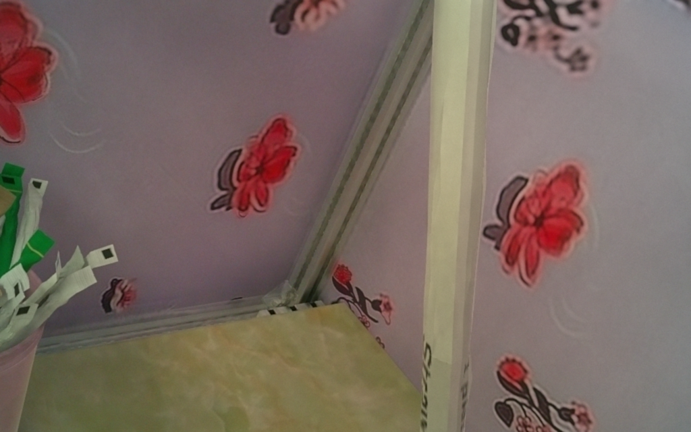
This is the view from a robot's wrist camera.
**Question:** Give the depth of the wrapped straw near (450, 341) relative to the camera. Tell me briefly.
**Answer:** 12.1 centimeters from the camera.

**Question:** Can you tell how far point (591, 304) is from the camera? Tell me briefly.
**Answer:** Looks like 64.4 centimeters.

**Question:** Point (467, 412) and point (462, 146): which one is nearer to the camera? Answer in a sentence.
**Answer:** Point (462, 146) sits closer.

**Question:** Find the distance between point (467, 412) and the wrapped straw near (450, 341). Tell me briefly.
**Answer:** Around 65.7 centimeters, point to point.

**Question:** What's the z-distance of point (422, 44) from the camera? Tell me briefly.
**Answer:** About 73.1 centimeters from the camera.

